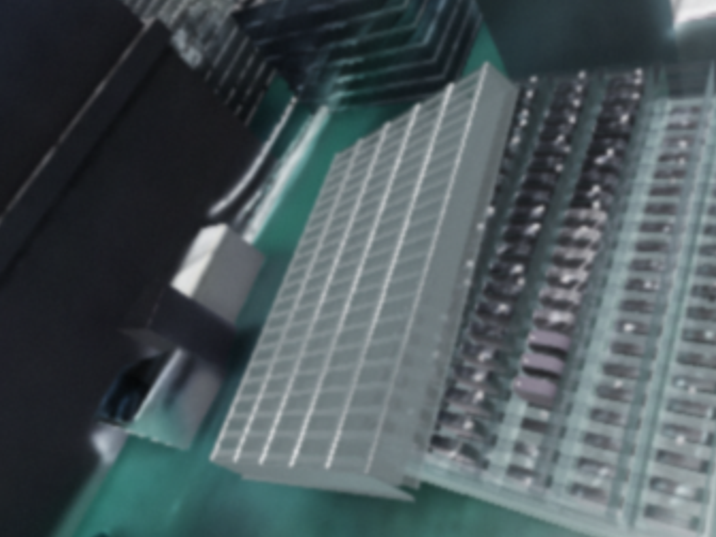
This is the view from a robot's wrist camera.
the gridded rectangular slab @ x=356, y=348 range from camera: 34.3cm
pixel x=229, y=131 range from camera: 60.2cm
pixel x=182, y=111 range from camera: 56.5cm
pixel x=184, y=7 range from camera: 71.8cm
